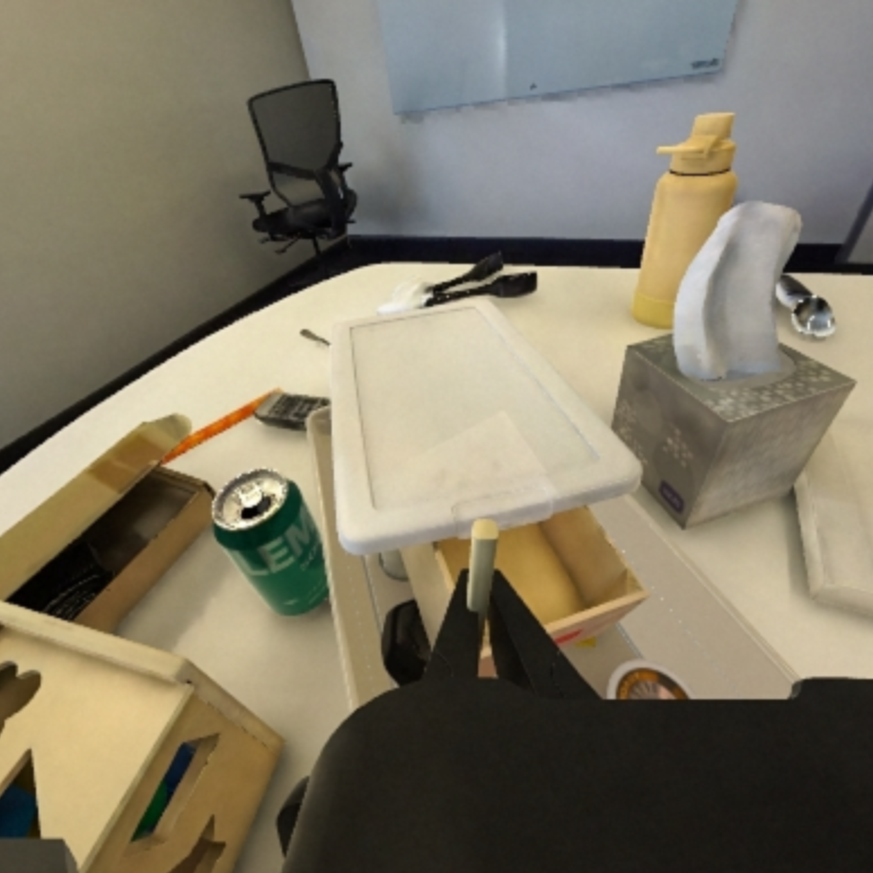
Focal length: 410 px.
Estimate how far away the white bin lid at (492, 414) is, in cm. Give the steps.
True size ≈ 20.3 cm
Edge pixels: (331, 441), (583, 399)
Size in the image = √((583 - 331)² + (441 - 399)²) = 255 px
Distance from the camera = focal length · true size / size in the image = 410 · 20.3 / 255 = 32.6 cm
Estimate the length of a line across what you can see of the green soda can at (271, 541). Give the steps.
True size ≈ 12.4 cm
Edge pixels: (239, 476), (306, 611)
Size in the image = √((306 - 239)² + (611 - 476)²) = 151 px
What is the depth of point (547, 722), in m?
0.024
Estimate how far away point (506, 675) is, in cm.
10.7
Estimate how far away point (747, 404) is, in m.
0.296
